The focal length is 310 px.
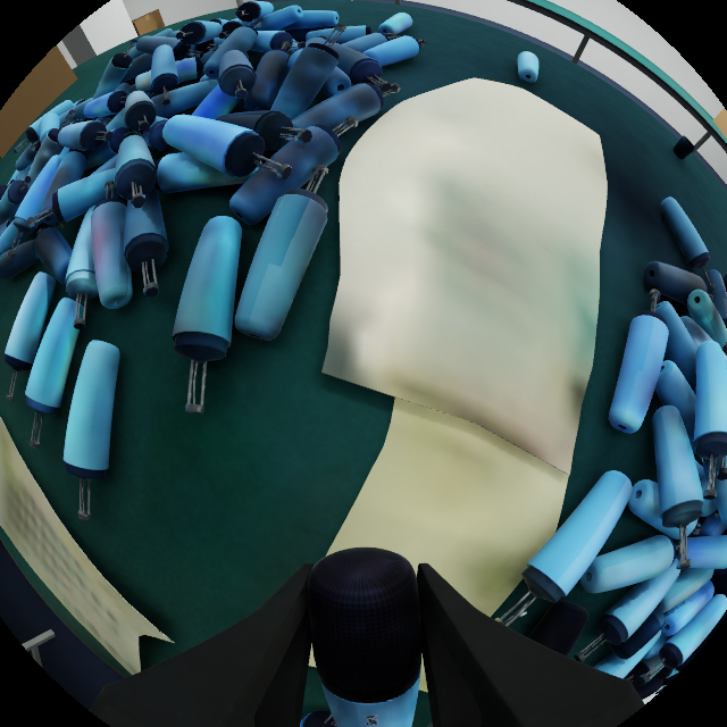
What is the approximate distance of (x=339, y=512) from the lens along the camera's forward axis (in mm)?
159

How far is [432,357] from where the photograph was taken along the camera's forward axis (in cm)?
17.2

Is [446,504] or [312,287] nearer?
[446,504]

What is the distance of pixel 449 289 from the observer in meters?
0.18

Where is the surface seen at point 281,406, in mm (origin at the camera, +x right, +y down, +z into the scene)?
(-48, 25, 171)

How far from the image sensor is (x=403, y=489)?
16.1 centimetres

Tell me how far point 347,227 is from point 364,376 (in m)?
0.10

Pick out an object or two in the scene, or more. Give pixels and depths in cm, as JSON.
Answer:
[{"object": "blue handle", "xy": [266, 308], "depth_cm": 15.5}, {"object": "dark cap", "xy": [384, 660], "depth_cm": 5.5}, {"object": "cream label sheet", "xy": [80, 560], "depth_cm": 13.0}, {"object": "blue cylinder", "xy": [48, 392], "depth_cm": 14.4}]

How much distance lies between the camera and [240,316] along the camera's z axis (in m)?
0.15

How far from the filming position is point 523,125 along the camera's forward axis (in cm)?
22.8

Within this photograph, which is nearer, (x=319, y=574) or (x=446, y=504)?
(x=319, y=574)

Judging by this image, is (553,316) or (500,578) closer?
(500,578)

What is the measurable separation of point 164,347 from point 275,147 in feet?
0.55

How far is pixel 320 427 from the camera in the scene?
6.64 inches

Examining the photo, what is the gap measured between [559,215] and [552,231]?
2.5cm

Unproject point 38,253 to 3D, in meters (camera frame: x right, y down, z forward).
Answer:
(-0.328, -0.110, 0.165)

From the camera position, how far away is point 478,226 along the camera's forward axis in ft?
0.63

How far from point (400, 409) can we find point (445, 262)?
9.8cm
